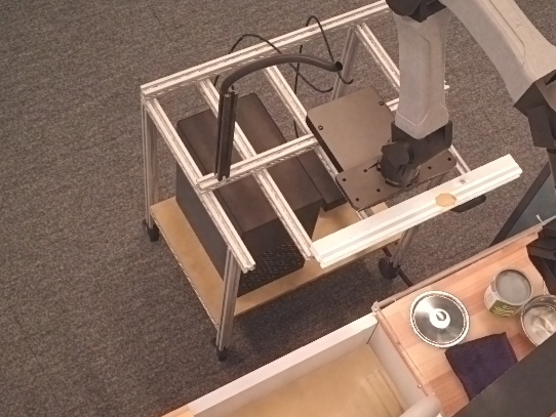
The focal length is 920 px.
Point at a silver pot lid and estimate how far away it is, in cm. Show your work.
Location: (435, 310)
Edges: (409, 318), (469, 318)
Size in pixels = 469 - 409 = 60 px
Real size ≈ 9.6 cm
Distance from the camera = focal length × real size / size in pixels = 920 × 9.6 / 60 = 147.2 cm
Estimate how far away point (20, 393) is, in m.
1.783
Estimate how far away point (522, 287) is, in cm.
140.8
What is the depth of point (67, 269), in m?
1.909
